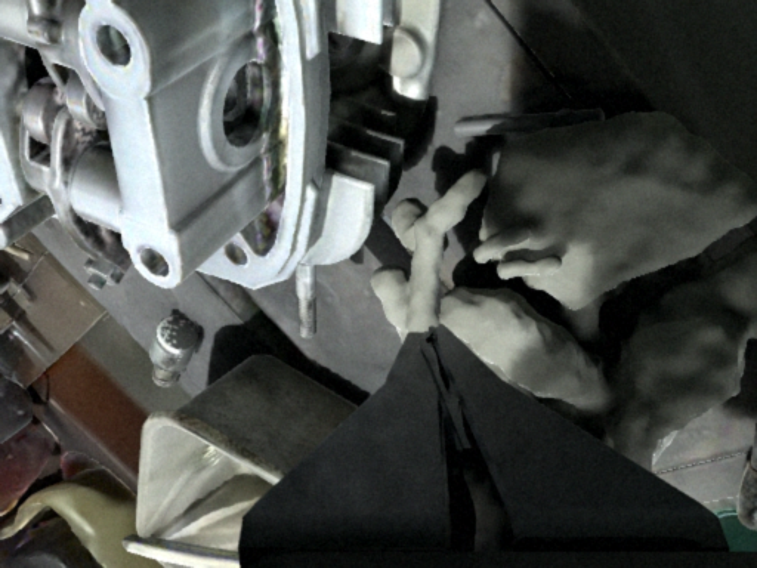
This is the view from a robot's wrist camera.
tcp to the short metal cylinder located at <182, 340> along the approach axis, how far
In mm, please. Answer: 187 mm.
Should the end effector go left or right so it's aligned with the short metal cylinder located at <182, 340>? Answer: Left.
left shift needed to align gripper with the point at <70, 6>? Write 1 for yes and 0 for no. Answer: 1
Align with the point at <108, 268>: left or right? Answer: Left.
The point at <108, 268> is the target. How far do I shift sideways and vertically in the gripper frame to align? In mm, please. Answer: 82 mm to the left / 19 mm down.
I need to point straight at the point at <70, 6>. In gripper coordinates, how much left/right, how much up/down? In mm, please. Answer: 74 mm to the left / 54 mm up.
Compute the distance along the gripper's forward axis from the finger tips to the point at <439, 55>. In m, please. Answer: 0.121 m.
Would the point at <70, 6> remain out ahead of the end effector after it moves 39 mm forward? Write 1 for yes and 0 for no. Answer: 1
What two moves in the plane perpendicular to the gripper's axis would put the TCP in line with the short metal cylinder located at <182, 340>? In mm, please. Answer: 98 mm to the left / 124 mm down.
